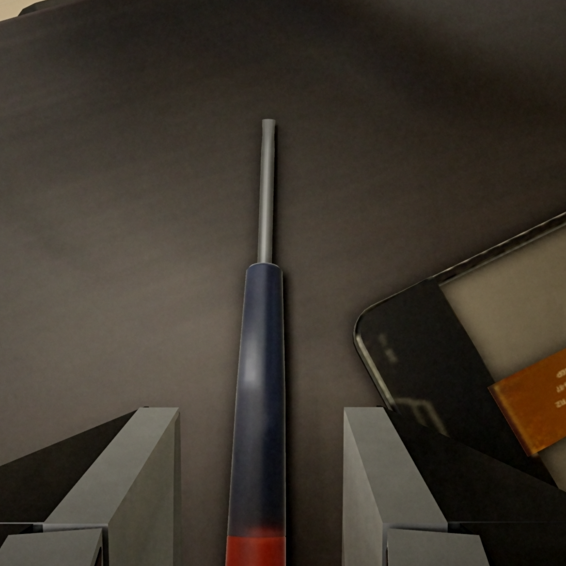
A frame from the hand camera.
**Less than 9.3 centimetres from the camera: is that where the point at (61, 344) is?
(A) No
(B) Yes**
A

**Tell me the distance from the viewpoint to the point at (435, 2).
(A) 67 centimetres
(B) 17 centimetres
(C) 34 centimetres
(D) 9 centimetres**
B

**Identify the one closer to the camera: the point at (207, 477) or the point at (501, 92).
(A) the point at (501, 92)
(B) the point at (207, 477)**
B

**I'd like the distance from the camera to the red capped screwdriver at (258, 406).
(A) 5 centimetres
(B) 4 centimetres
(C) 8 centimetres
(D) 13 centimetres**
D

